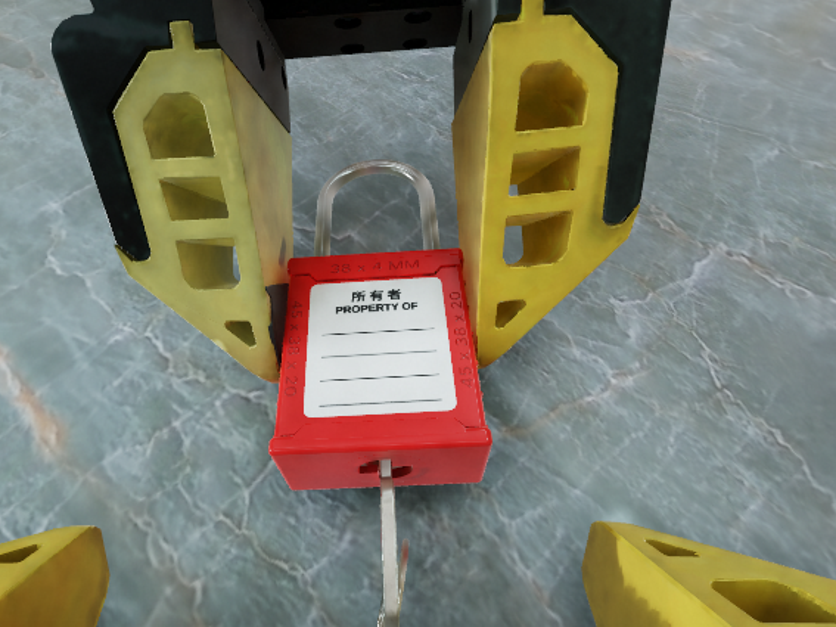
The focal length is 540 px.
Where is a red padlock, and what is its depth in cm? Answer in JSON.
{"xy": [403, 351], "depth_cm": 10.0}
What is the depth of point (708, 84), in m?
0.21
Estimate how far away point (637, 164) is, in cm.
8.7
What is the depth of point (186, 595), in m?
0.11
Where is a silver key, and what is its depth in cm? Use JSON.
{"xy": [387, 502], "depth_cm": 8.2}
